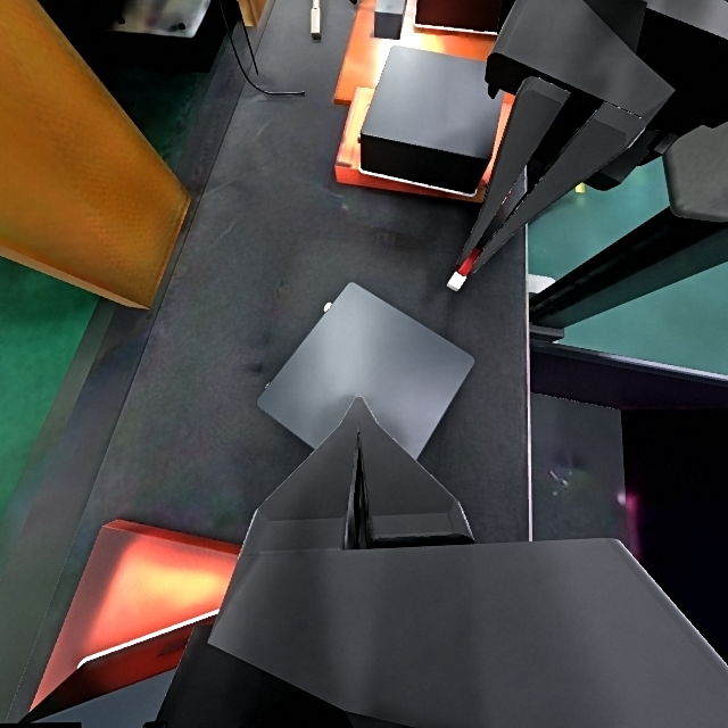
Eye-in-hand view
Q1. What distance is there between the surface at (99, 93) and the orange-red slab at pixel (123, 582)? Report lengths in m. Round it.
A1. 0.30

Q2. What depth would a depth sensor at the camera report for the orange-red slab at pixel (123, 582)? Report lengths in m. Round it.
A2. 0.13

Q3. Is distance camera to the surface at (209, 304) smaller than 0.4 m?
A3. Yes

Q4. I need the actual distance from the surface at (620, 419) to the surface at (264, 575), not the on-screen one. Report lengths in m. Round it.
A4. 0.83

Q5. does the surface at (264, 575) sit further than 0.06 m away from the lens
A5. No

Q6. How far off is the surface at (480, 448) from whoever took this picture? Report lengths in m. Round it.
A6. 0.16

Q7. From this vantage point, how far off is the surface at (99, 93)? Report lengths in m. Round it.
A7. 0.13

